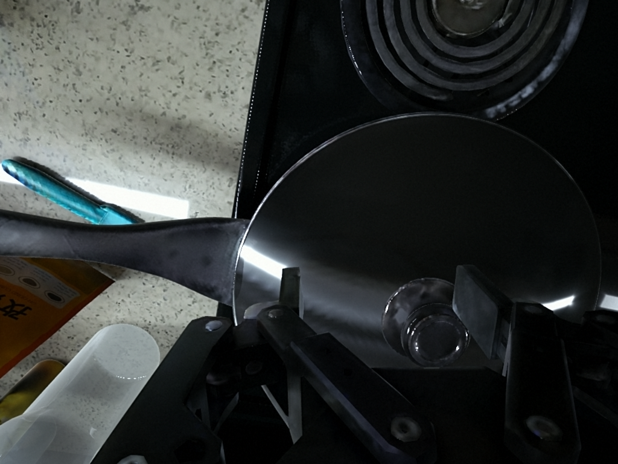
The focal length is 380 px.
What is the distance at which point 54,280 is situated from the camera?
1.126ft

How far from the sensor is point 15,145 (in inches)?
13.89

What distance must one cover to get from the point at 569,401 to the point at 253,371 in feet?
0.264

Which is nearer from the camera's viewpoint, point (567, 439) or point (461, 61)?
point (567, 439)

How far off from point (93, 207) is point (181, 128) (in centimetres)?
11.3

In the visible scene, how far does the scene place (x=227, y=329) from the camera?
0.110m

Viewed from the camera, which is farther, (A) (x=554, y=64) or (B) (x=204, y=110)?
(B) (x=204, y=110)

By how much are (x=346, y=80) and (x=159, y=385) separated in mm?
271

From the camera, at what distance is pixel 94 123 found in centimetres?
34.9

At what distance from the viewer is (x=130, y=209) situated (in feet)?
1.227

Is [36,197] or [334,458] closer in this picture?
[334,458]

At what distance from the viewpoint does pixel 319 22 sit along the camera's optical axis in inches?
11.29

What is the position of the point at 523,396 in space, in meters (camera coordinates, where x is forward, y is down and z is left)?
(0.077, 0.033, -0.044)

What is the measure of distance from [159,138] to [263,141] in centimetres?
11.7

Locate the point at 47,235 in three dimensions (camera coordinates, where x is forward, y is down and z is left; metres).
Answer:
(0.232, 0.002, 0.160)

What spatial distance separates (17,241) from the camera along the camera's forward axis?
8.99 inches

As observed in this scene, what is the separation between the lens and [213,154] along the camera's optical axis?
36.1 cm
